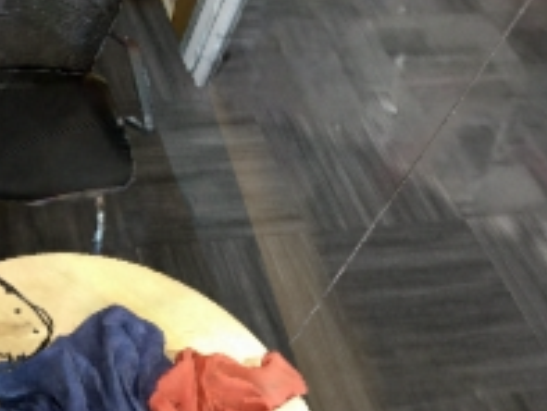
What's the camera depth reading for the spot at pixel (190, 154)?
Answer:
306cm.
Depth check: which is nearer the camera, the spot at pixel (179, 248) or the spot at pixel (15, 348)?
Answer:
The spot at pixel (15, 348).
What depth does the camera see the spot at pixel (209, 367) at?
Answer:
170cm.
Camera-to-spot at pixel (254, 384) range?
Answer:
175cm.
